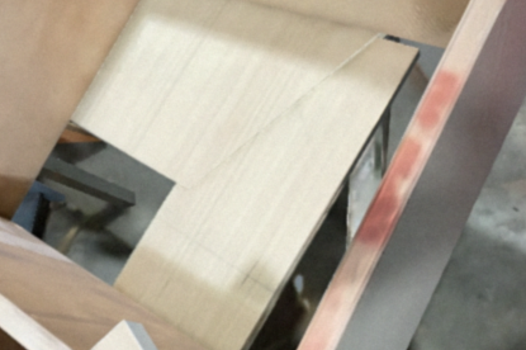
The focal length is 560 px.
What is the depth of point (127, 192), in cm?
158.5
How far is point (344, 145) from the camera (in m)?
0.627
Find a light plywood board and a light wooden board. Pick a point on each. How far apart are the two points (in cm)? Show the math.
Light plywood board: pixel (211, 284), depth ≈ 63.0 cm
Light wooden board: pixel (162, 77), depth ≈ 75.4 cm
Gap across the image ≈ 26.1 cm
Depth gap = 75.4 - 63.0 = 12.4 cm
Straight-line distance = √(gap across the image² + depth gap²) = √(26.1² + 12.4²) = 28.9 cm
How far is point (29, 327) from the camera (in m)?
0.360
